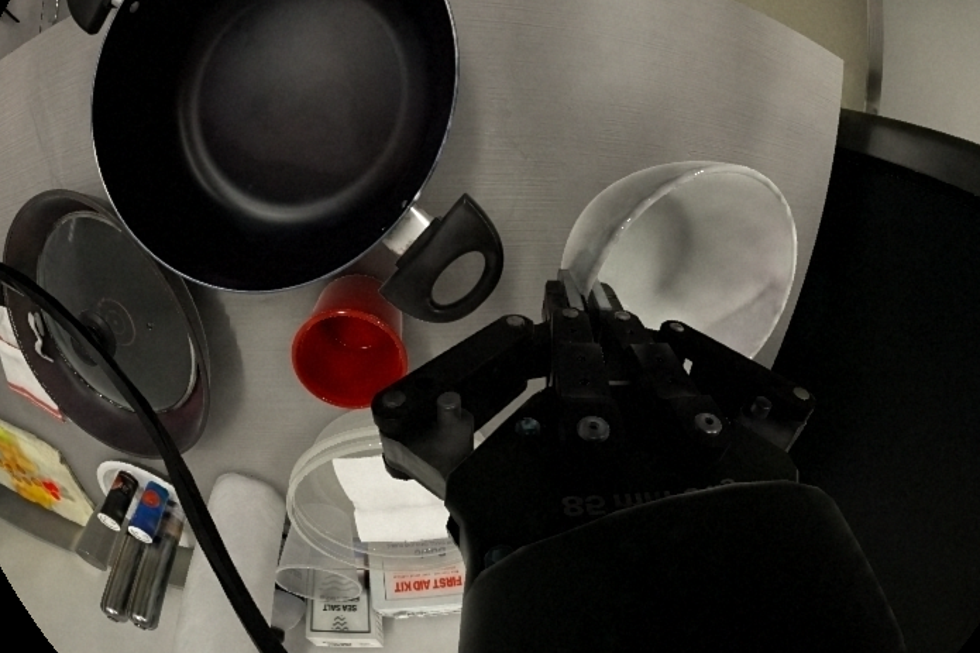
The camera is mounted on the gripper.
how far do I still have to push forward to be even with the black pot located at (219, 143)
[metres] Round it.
Roughly 0.12 m.
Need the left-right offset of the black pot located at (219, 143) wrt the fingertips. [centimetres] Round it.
26 cm to the left.
